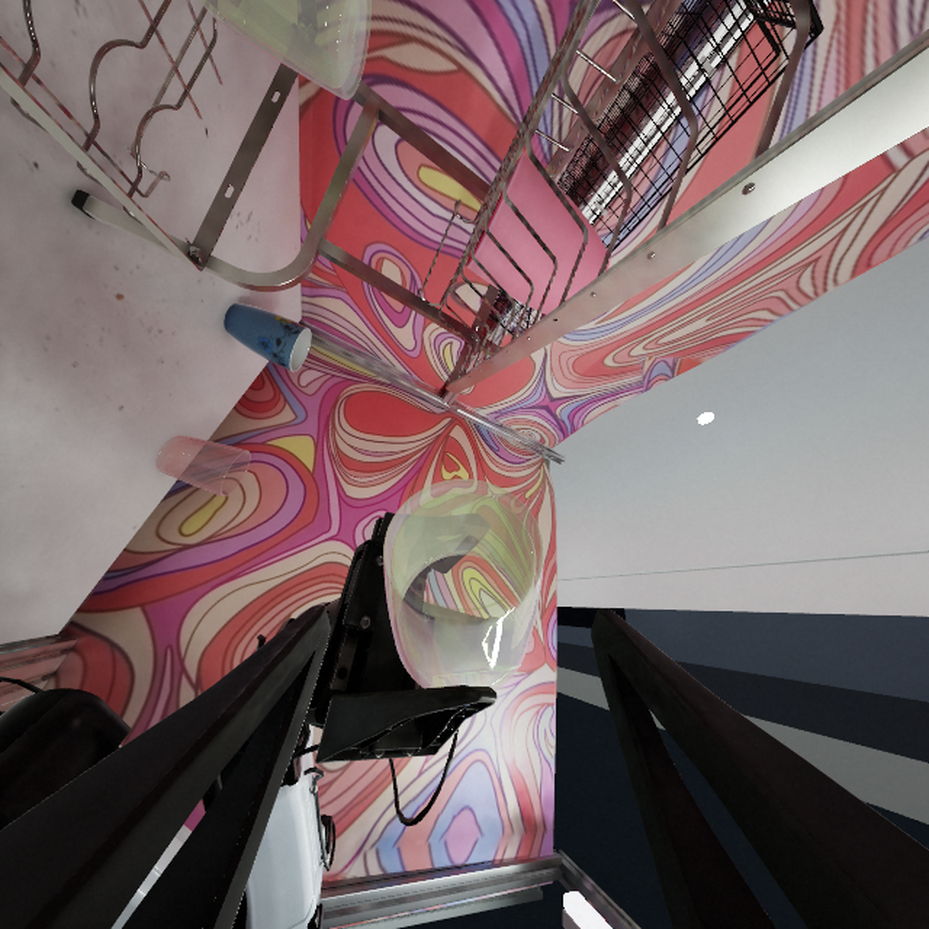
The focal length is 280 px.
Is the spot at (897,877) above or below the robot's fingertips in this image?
below
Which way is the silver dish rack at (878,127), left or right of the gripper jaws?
right
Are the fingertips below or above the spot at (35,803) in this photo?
above
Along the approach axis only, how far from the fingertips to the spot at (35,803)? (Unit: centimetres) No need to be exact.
1 cm
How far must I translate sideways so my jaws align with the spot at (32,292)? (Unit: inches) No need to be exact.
left: 13 in
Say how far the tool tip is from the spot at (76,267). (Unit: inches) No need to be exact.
16 in
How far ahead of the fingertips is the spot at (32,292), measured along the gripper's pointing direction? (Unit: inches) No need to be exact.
7 in
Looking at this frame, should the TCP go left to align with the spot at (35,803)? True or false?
true
